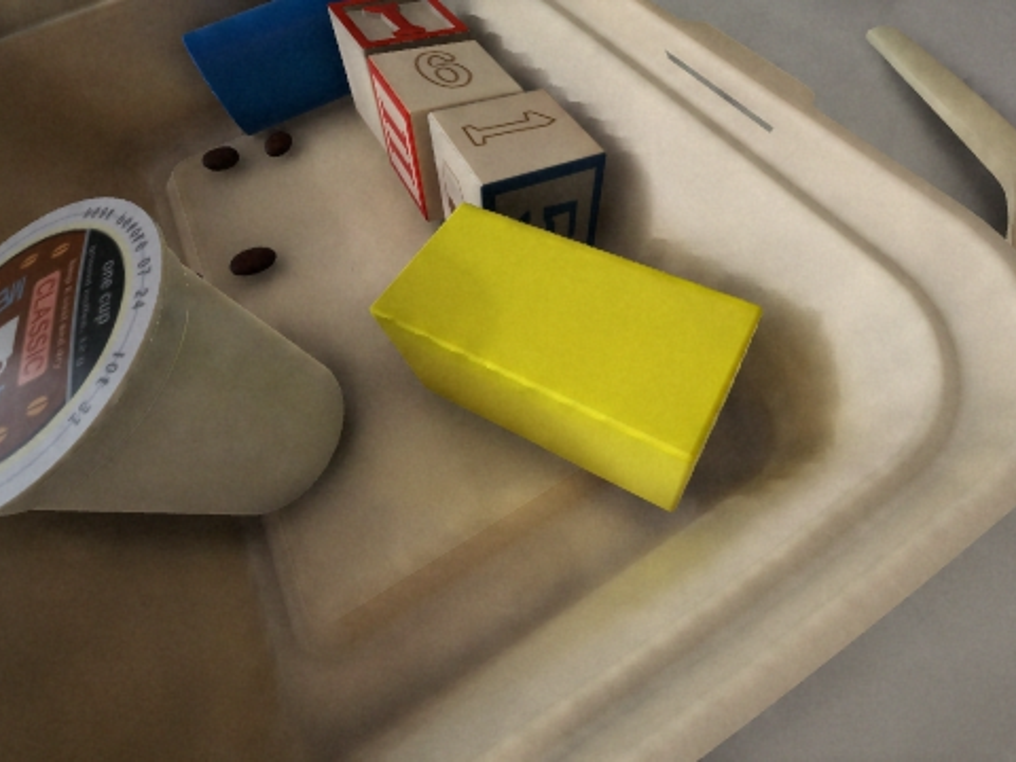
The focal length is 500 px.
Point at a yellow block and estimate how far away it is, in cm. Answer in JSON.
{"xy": [502, 310], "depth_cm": 8.3}
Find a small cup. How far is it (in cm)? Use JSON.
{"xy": [17, 346], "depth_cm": 6.7}
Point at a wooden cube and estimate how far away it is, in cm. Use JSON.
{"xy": [424, 73], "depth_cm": 12.1}
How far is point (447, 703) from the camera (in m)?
0.074
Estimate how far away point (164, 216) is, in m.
0.155
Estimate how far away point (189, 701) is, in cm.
8.1
